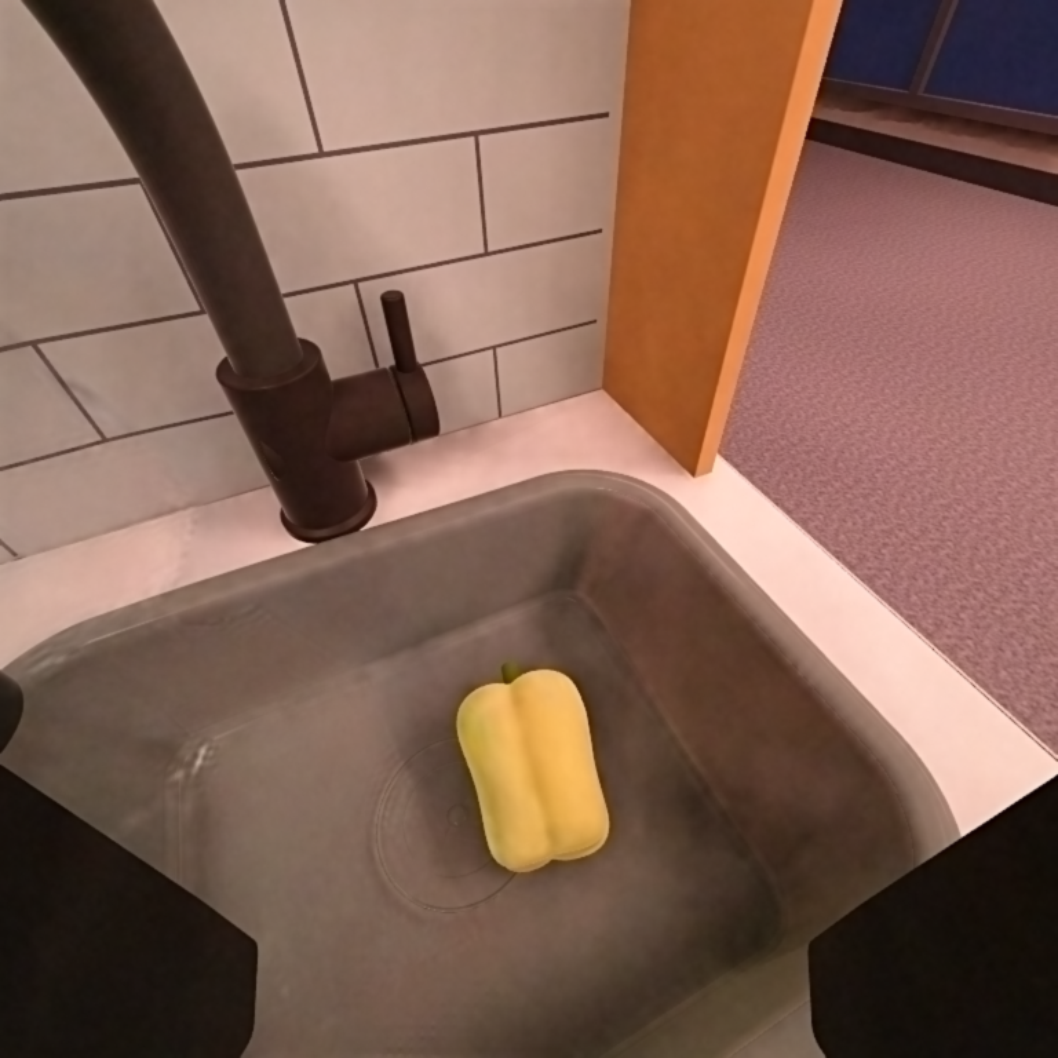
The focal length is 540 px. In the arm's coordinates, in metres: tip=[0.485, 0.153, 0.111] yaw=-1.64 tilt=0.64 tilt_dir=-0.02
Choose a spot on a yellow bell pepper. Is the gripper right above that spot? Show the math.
Yellow bell pepper: at (522, 776)
Where the gripper would land: (543, 1015)
Gap right in the picture ≈ -0.005 m
Gap up in the picture ≈ 0.054 m
Picture right, in the arm's axes = (cos(yaw), sin(yaw)) = (cos(-1.64), sin(-1.64)) = (-0.069, -0.998)
Picture up, in the arm's axes = (-sin(yaw), cos(yaw)) = (0.998, -0.069)
Move = gap right × picture right + gap up × picture up = -0.005 × (-0.069, -0.998) + 0.054 × (0.998, -0.069) = (0.054, 0.001) m
Target = tip + move = (0.485, 0.153) + (0.054, 0.001) = (0.539, 0.154) m
Length of the move = √(0.054² + 0.001²) = 0.054 m
Lined up (within 0.02 m)? 0.054 ≥ 0.02, so no
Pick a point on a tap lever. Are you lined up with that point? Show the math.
Tap lever: at (423, 407)
Where the gripper would land: (543, 1015)
Gap right in the picture ≈ -0.038 m
Gap up in the picture ≈ 0.155 m
Picture right, in the arm's axes = (cos(yaw), sin(yaw)) = (cos(-1.64), sin(-1.64)) = (-0.069, -0.998)
Picture up, in the arm's axes = (-sin(yaw), cos(yaw)) = (0.998, -0.069)
Move = gap right × picture right + gap up × picture up = -0.038 × (-0.069, -0.998) + 0.155 × (0.998, -0.069) = (0.157, 0.027) m
Target = tip + move = (0.485, 0.153) + (0.157, 0.027) = (0.642, 0.180) m
Length of the move = √(0.157² + 0.027²) = 0.159 m
Lined up (within 0.02 m)? 0.159 ≥ 0.02, so no
